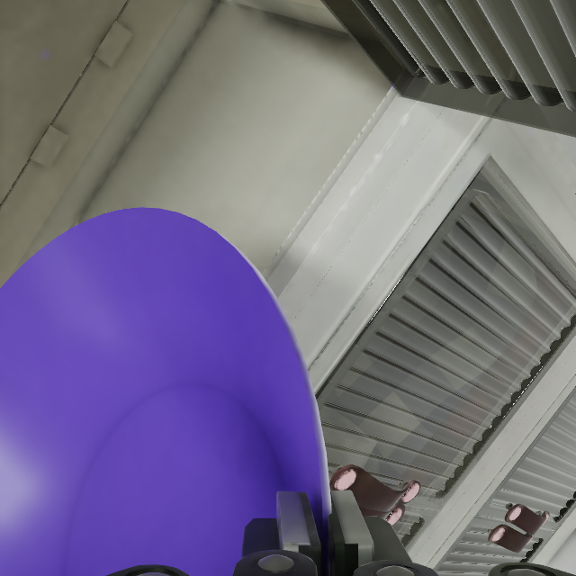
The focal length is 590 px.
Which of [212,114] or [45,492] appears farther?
[212,114]

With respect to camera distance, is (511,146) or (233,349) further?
(511,146)

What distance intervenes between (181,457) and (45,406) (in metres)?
0.07

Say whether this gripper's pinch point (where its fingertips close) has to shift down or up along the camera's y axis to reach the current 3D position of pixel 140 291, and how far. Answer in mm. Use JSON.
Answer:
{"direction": "up", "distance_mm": 52}

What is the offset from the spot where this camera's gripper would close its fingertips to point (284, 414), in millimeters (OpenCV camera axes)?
(-7, -20, 27)

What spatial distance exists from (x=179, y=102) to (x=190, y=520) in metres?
0.34

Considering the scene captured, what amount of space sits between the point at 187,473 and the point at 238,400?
0.03 m

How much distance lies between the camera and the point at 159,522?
0.20 metres

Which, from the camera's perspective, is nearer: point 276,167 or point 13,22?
point 276,167

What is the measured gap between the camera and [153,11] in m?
0.45

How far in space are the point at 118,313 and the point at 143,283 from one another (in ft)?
0.07

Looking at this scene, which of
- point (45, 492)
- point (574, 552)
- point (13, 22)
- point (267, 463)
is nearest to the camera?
point (267, 463)

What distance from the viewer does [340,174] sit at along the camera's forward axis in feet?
0.83

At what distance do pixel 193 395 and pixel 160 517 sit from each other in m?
0.04

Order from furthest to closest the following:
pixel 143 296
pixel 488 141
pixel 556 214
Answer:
pixel 556 214 → pixel 488 141 → pixel 143 296

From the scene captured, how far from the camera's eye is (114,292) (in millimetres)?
215

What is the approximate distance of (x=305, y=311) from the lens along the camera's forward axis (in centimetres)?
26.6

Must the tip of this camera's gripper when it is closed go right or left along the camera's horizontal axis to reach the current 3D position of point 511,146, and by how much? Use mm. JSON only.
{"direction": "right", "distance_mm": 102}

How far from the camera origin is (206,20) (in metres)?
0.47

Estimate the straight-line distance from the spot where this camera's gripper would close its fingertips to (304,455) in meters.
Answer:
0.02

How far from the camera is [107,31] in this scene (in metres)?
0.43

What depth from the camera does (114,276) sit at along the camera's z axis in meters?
0.21

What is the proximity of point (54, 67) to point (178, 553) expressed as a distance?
36.4cm

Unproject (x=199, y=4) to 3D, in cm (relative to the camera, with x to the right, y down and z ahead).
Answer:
(-6.9, -22.0, 46.1)

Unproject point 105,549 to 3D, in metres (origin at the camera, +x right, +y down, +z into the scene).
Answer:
(-0.066, 0.095, 0.216)

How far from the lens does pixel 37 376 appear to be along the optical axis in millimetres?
235

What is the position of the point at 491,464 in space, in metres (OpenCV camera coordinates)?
(0.156, 0.136, 0.456)
